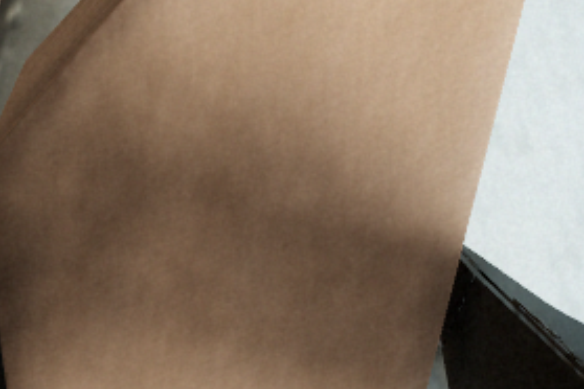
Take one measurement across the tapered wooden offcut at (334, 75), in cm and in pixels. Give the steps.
Physical span: about 6.4 cm
Edges: (71, 9), (495, 116)
Span in the image = sqrt((495 - 71)^2 + (116 - 9)^2) = 437 px
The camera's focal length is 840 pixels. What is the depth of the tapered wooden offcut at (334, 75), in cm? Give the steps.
Distance = focal length * physical span / span in the image = 840 * 6.4 / 437 = 12.3 cm
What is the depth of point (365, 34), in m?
0.12
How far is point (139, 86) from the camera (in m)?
0.11
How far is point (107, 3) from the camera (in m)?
0.11
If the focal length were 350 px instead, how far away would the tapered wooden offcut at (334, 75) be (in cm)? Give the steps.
Distance = focal length * physical span / span in the image = 350 * 6.4 / 437 = 5.1 cm
